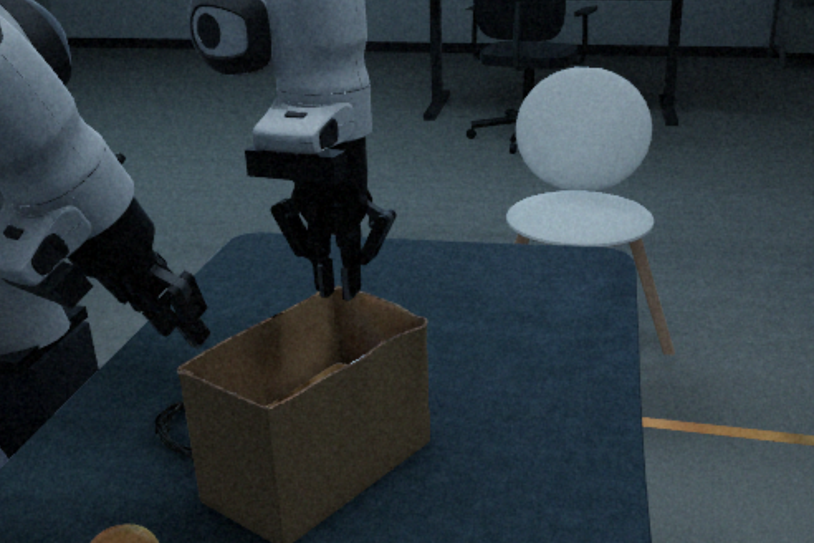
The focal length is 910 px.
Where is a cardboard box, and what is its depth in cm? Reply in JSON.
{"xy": [339, 432], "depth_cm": 90.8}
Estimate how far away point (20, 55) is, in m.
0.65
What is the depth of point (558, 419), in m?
1.09
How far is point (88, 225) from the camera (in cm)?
72.0
